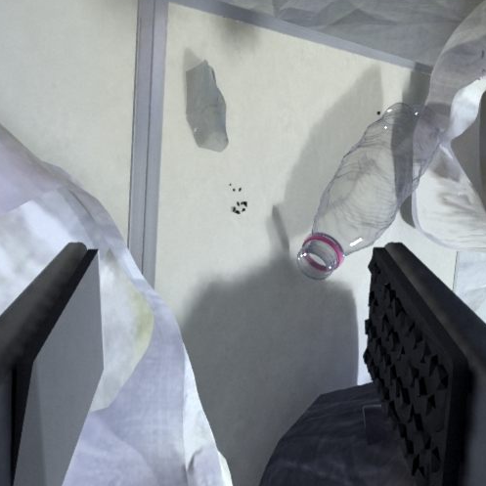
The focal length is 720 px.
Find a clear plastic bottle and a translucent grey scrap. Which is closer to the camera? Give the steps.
Clear plastic bottle: pixel (355, 190), depth ≈ 51.6 cm
Translucent grey scrap: pixel (198, 114), depth ≈ 39.9 cm
Depths: 39.9 < 51.6
Closer: translucent grey scrap
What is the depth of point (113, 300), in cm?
34.7
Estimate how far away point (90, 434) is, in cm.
34.2
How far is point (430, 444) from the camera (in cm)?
9.7
